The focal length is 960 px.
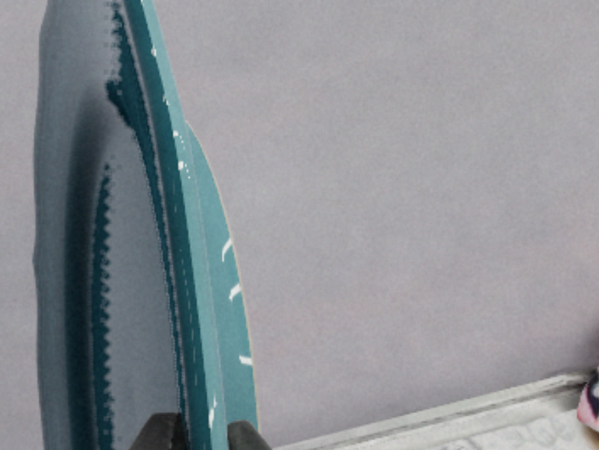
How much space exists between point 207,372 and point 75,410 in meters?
0.174

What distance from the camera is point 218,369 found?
4.64 inches

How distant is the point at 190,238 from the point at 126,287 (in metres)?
0.101

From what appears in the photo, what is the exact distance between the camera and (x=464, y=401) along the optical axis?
761 mm

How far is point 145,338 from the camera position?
0.657ft

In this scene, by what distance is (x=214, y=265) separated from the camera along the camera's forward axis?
0.162m

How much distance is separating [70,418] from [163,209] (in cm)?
17.3

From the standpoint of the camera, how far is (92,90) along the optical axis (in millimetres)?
217

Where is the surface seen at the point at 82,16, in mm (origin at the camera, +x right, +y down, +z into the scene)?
(-47, -45, 205)

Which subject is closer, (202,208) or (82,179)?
(202,208)

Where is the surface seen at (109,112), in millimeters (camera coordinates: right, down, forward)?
(-43, -25, 216)

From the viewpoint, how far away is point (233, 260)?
0.165 metres

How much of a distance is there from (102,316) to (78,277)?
0.025 meters

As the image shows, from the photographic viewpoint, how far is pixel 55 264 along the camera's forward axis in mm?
283

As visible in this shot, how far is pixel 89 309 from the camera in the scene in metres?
0.271

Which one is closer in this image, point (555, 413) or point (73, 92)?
point (73, 92)

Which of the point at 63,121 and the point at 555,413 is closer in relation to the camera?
the point at 63,121
